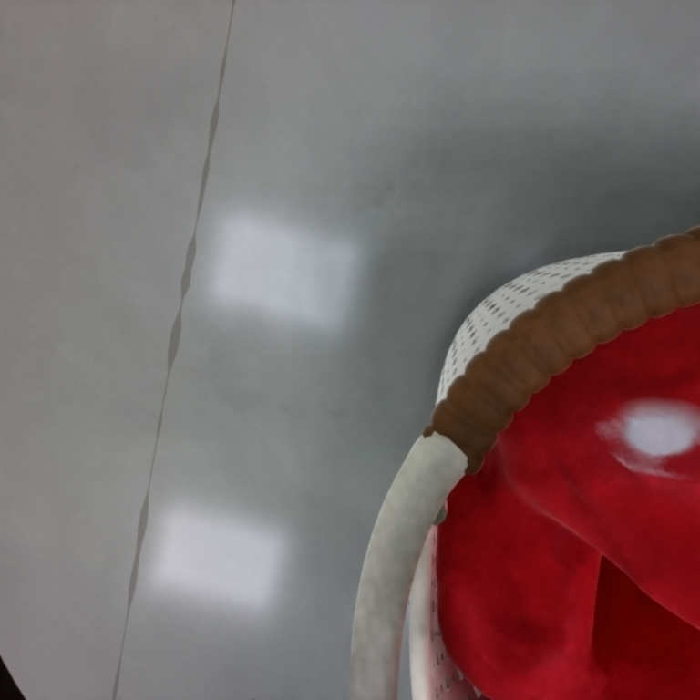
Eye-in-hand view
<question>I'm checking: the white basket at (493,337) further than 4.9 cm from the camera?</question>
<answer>Yes</answer>
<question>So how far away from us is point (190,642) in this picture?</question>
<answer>30.8 cm</answer>
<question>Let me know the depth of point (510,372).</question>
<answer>10.8 cm</answer>
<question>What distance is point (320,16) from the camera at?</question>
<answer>23.2 cm</answer>
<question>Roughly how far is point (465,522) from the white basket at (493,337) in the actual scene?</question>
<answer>11.9 cm</answer>
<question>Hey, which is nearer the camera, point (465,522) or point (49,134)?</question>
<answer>Point (465,522)</answer>
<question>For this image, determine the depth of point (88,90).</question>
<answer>24.3 cm</answer>
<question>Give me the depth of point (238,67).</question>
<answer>23.8 cm</answer>
